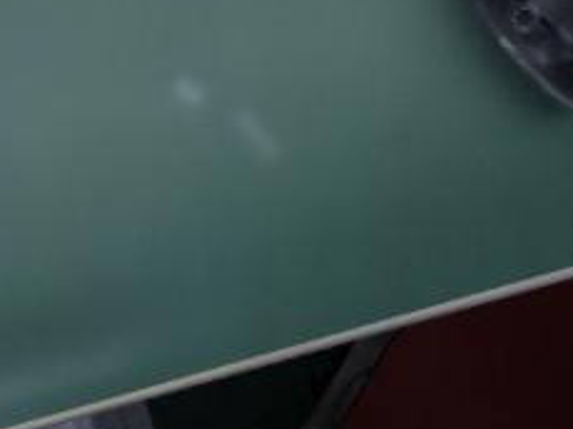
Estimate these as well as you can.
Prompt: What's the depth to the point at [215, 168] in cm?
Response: 22.5 cm

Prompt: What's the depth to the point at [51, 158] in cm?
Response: 22.3 cm

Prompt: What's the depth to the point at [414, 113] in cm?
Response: 22.6 cm

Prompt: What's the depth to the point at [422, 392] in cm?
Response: 69.1 cm

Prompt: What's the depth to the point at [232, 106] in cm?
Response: 22.4 cm

